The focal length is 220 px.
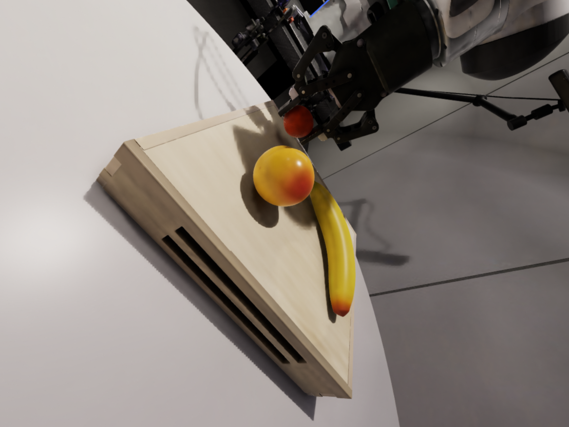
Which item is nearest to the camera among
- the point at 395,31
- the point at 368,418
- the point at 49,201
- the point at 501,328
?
the point at 49,201

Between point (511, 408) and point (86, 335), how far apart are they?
0.992 metres

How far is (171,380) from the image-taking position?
0.154m

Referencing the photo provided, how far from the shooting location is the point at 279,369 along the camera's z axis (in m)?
0.233

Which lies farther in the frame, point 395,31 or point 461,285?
point 461,285

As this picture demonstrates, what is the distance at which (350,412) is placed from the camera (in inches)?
11.90

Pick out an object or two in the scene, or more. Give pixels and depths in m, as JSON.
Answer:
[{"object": "round fruit", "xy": [277, 177], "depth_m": 0.189}, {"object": "yellow banana", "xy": [338, 277], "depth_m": 0.258}]

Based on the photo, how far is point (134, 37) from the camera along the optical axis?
0.792 ft

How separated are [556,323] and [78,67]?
117.3 centimetres

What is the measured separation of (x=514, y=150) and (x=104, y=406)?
5.297ft

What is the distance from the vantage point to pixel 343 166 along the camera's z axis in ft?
6.562

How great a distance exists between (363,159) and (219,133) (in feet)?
6.062

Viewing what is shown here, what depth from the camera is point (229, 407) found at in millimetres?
179

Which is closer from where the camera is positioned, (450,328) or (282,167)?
(282,167)

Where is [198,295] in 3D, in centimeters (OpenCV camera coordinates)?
(-7.6, 7.1, 19.2)

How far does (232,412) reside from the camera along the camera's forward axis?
0.588ft

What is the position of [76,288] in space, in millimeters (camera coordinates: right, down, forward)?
(-127, 45, 133)

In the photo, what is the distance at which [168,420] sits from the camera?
145mm
